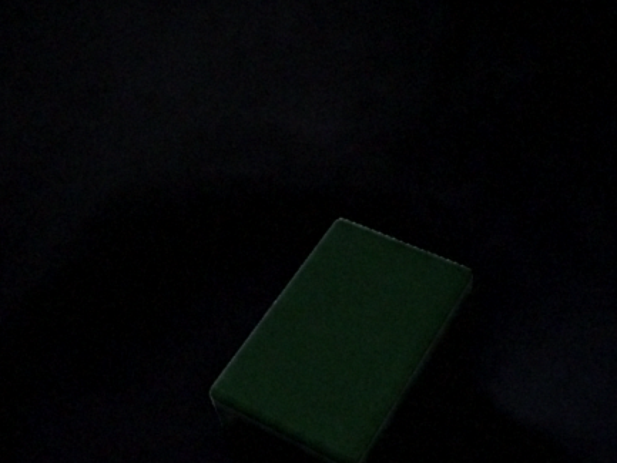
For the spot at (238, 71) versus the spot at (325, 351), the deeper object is the spot at (238, 71).
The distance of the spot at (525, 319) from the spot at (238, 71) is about 9 centimetres.
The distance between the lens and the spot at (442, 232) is 19 centimetres.
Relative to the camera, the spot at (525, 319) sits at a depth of 17 centimetres.
